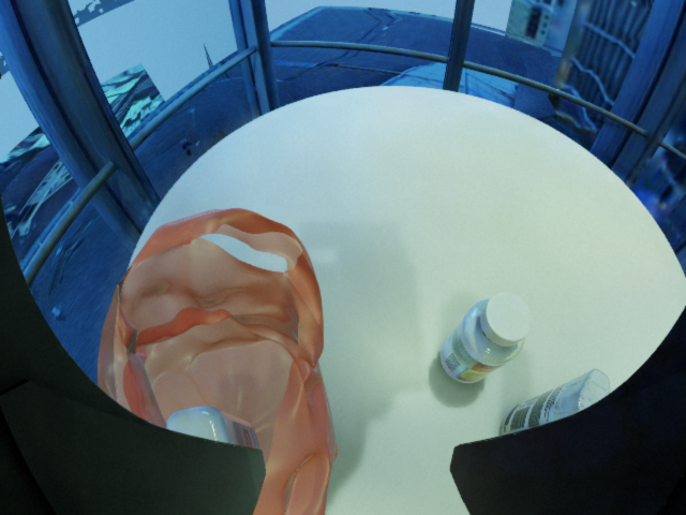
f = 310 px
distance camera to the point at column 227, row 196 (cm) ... 40.7
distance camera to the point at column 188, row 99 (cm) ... 92.3
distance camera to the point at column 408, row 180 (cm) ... 42.5
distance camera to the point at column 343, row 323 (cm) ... 30.4
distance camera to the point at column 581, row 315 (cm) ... 30.1
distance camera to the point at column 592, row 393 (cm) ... 14.4
